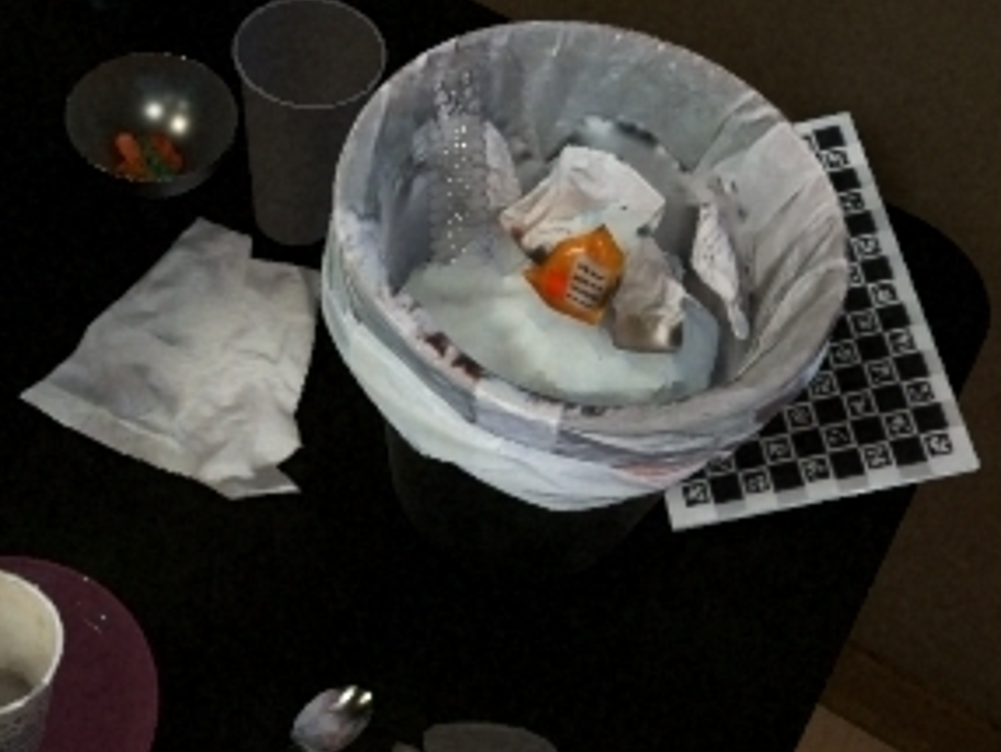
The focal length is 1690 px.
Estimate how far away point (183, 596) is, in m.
1.038
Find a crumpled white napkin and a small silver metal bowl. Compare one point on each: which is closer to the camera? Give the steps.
Crumpled white napkin: at (215, 379), depth ≈ 112.7 cm
Small silver metal bowl: at (124, 85), depth ≈ 124.4 cm
Compare the depths: 112.7 < 124.4
Closer to the camera: crumpled white napkin
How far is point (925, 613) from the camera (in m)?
1.621
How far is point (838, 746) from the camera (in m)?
1.757
